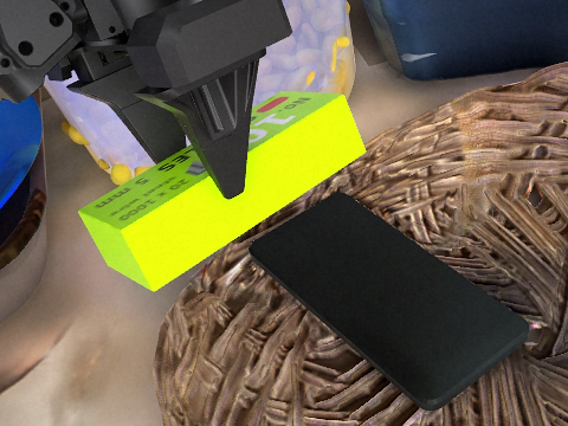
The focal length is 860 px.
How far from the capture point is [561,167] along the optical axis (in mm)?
563

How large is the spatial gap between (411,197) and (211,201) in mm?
194

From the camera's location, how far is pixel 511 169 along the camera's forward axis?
1.896 feet

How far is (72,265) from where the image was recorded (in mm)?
650

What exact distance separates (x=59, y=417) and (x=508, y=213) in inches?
12.33

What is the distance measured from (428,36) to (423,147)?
108 millimetres

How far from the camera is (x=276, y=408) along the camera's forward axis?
47.2 cm

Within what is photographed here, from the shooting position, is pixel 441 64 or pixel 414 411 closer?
pixel 414 411

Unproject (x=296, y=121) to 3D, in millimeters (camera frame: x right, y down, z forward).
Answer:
(7, -48, 451)

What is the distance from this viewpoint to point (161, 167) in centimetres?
47.2

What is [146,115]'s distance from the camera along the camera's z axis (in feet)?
1.565

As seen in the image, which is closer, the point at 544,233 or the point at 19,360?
the point at 544,233

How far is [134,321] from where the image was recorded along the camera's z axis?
588 mm

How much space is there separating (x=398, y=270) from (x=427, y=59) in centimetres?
23.1

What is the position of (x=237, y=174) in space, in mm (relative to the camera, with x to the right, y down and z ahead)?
(-23, -19, 428)

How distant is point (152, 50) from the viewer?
34.8cm

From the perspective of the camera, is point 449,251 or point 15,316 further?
point 15,316
